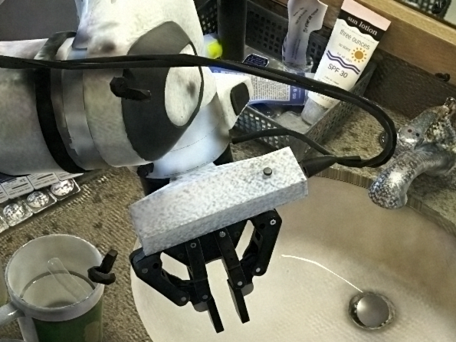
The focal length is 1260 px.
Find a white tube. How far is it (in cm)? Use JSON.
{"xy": [355, 40], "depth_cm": 142.5}
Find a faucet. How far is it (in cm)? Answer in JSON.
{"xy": [438, 123], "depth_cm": 136.6}
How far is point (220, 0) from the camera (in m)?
1.48
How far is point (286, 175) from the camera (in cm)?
95.6
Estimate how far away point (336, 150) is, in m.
1.45
